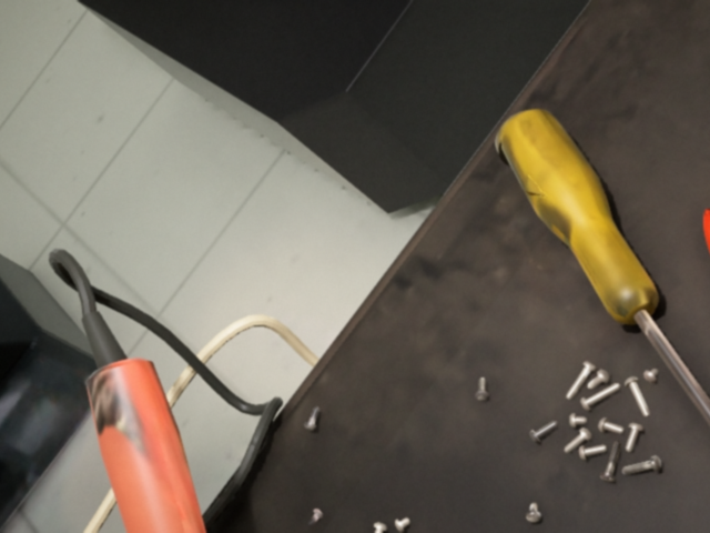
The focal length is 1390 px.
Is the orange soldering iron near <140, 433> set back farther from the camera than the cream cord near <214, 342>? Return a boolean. false
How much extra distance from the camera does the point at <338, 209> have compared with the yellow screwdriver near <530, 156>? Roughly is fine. approximately 1.16m
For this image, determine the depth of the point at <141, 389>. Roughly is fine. approximately 0.50m
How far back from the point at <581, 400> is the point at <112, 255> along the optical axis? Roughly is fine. approximately 1.41m
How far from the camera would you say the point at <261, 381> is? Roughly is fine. approximately 1.64m
